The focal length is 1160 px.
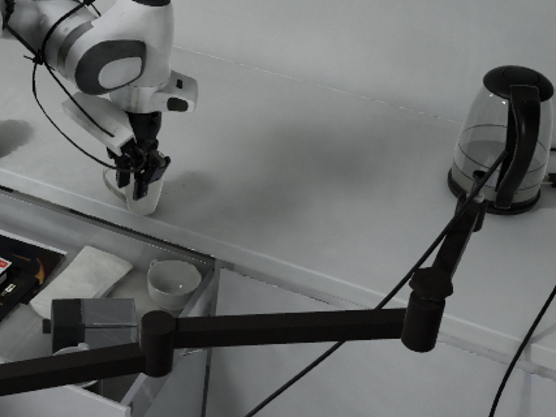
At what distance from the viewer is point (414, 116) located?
7.677 feet

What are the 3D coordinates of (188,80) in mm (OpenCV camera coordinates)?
(-132, -189, 1703)

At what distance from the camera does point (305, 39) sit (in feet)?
7.72

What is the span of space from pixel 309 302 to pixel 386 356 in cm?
15.0

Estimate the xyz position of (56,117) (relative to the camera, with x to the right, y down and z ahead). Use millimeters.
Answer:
(-425, -173, 2195)

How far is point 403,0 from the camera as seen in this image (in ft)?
7.33

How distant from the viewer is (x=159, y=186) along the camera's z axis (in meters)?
1.95

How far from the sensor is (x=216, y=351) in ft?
6.86

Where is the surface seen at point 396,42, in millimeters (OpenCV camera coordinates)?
(230, -325, 2288)

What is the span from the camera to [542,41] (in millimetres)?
2187

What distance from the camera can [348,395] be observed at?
203.4 cm

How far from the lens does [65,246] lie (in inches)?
86.45

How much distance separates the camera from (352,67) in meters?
2.35
